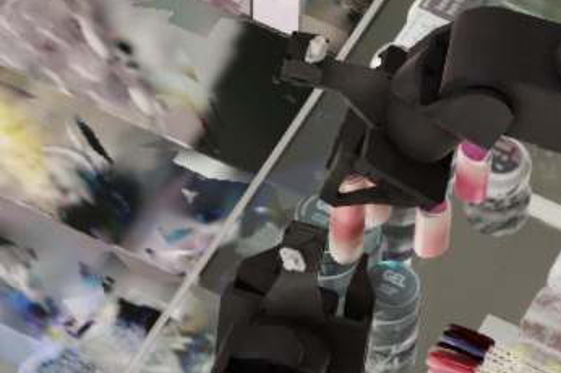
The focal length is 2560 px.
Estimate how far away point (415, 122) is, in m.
1.658
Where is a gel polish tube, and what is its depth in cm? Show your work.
Location: (352, 242)
Endpoints: (329, 238), (364, 238)
Size in the image = 364 − 329 = 35 px
Real size ≈ 2.5 cm
Distance from the camera = focal length × real size ÷ size in the image = 2560 × 2.5 ÷ 35 = 182.9 cm
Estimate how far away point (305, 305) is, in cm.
169.4
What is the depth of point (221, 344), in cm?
168.2
